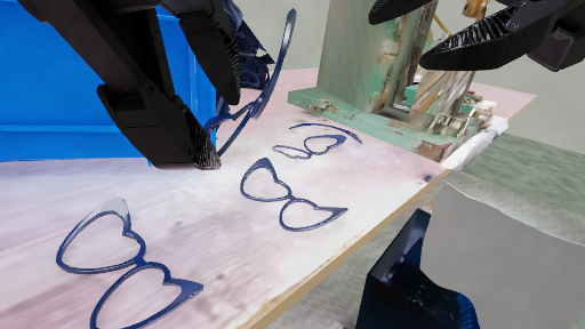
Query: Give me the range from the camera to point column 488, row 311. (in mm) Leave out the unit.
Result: 599
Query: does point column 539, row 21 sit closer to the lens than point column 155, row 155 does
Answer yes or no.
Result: no
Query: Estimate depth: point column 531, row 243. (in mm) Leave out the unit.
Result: 406
